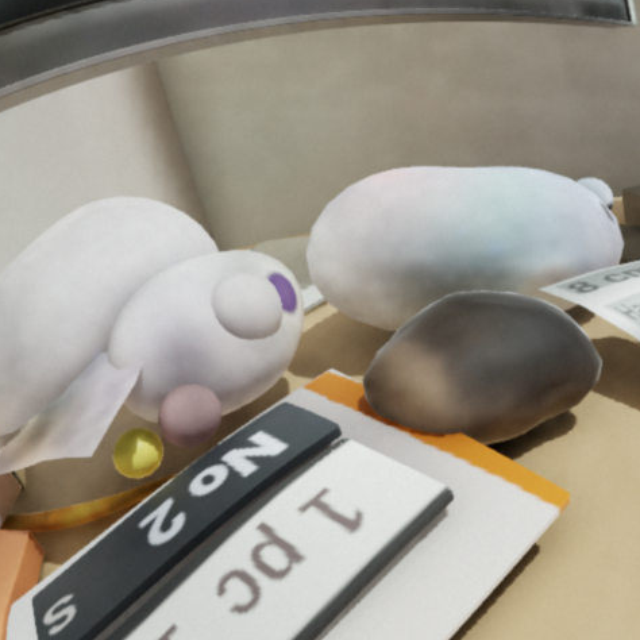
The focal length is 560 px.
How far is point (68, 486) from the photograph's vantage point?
126 mm

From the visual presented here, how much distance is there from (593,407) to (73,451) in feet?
0.285

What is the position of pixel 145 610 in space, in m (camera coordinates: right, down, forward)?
(-0.024, 0.035, 0.061)

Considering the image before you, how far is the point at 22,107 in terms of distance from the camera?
15.59 inches

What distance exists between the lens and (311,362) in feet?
0.473

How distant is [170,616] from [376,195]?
9.2cm

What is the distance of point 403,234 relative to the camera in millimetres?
113

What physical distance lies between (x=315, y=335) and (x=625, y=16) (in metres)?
0.231

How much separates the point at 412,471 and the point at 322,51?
16.65 inches

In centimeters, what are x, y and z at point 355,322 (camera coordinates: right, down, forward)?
(1.0, 0.1, 16.3)

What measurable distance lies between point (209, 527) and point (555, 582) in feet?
0.148

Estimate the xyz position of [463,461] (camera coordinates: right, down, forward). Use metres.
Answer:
(0.019, 0.018, 0.070)

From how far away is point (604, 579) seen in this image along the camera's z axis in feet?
0.174

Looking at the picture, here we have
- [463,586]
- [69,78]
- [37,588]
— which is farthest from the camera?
[69,78]

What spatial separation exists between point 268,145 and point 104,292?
408mm

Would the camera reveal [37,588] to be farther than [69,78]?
No

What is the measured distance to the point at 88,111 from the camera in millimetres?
447

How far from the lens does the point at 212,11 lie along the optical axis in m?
0.132

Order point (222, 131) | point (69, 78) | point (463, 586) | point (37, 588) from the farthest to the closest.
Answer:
point (222, 131) → point (69, 78) → point (37, 588) → point (463, 586)

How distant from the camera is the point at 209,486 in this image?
0.254 feet

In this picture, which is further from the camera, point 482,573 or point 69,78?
point 69,78

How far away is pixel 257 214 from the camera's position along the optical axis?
52.0 cm
